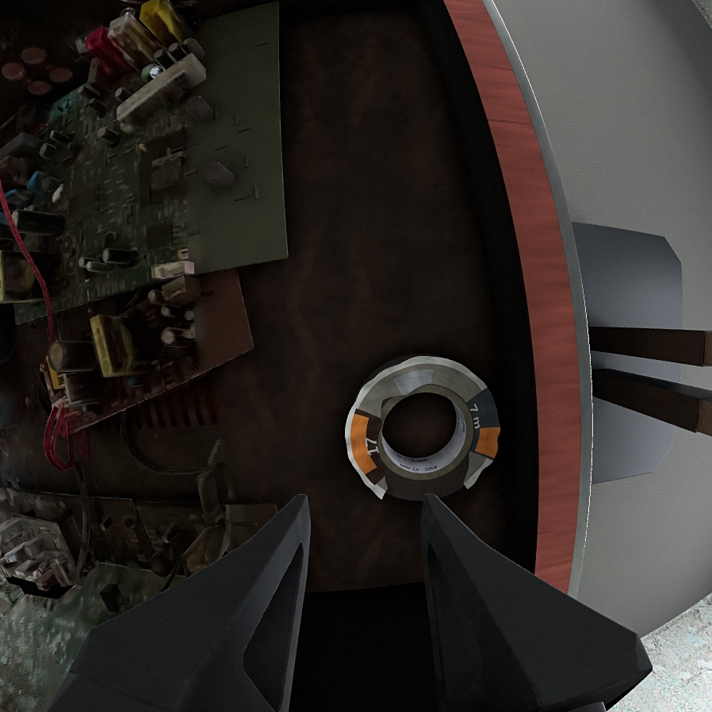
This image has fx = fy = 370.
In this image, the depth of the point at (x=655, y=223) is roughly 884 millimeters.
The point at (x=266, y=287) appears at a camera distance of 157 millimeters.
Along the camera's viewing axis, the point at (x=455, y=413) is 160 millimeters out.
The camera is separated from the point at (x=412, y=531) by 167 millimeters.
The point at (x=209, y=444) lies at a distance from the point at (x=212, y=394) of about 25 millimeters.
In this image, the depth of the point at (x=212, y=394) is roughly 163 millimeters.
